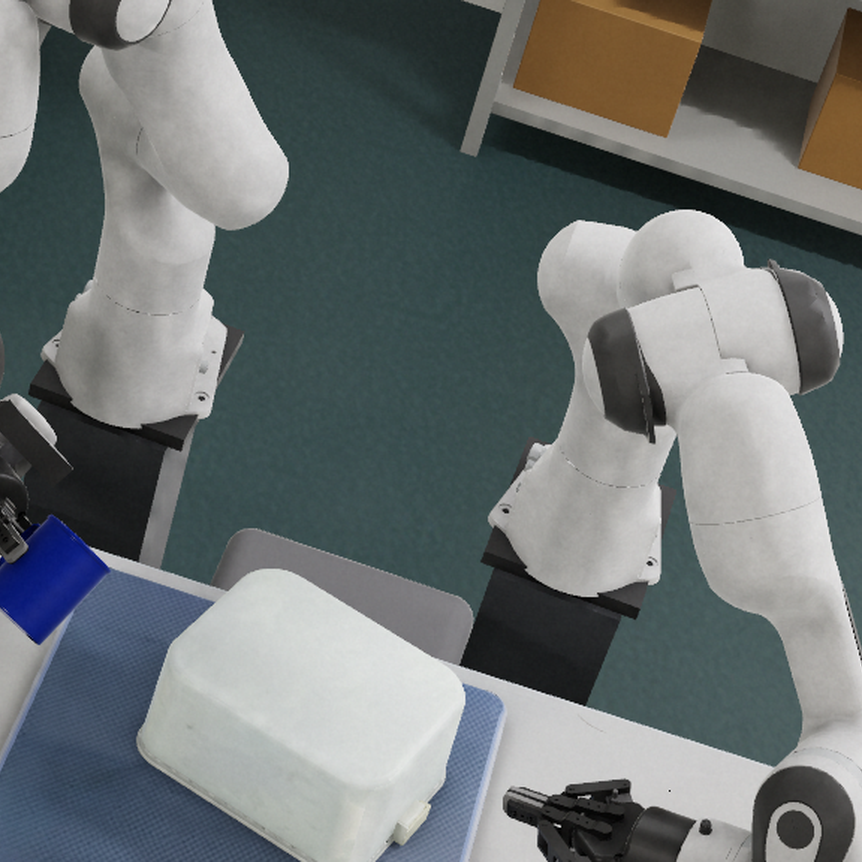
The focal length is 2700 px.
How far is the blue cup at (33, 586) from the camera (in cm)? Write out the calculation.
Real size ≈ 9.0 cm
Edges: (6, 615), (80, 538)
Apparent size = sqrt((80 - 6)^2 + (615 - 538)^2) = 107 px
Depth = focal length * real size / apparent size = 2700 * 9.0 / 107 = 227.1 cm
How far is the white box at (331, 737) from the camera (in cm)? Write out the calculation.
Real size ≈ 28.0 cm
Edges: (173, 640), (430, 798)
Apparent size = sqrt((430 - 173)^2 + (798 - 640)^2) = 302 px
Depth = focal length * real size / apparent size = 2700 * 28.0 / 302 = 250.3 cm
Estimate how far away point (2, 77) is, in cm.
227.4
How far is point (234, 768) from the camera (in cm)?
238.2
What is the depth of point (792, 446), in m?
2.17
